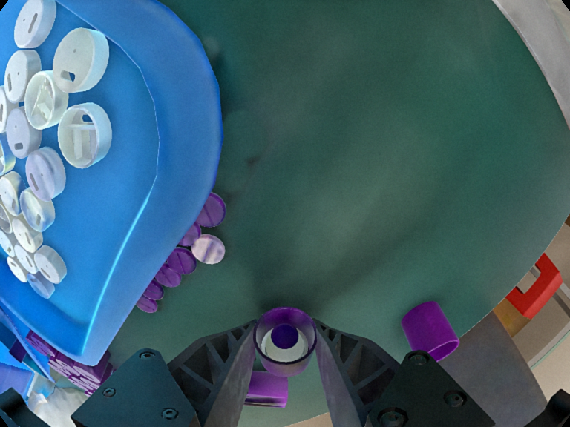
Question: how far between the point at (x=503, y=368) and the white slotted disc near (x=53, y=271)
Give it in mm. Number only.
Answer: 360

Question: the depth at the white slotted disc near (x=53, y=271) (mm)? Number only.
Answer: 87

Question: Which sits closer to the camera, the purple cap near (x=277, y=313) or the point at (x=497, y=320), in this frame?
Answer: purple cap near (x=277, y=313)

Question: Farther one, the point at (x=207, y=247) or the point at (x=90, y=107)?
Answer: point at (x=207, y=247)

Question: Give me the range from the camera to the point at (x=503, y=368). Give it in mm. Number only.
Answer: 126

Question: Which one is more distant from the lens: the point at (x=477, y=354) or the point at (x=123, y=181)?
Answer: point at (x=477, y=354)

